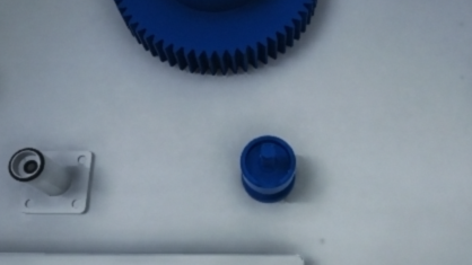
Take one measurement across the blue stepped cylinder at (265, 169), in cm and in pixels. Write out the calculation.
True size ≈ 1.3 cm
Edge pixels: (241, 169), (294, 169)
Apparent size = 294 - 241 = 53 px
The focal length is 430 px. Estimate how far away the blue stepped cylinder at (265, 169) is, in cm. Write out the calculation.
Depth = focal length · true size / apparent size = 430 · 1.3 / 53 = 10.5 cm
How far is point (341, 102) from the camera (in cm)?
12.4
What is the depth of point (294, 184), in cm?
11.5
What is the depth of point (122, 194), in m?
0.116
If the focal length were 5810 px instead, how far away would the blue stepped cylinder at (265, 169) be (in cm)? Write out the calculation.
Depth = focal length · true size / apparent size = 5810 · 1.3 / 53 = 142.5 cm
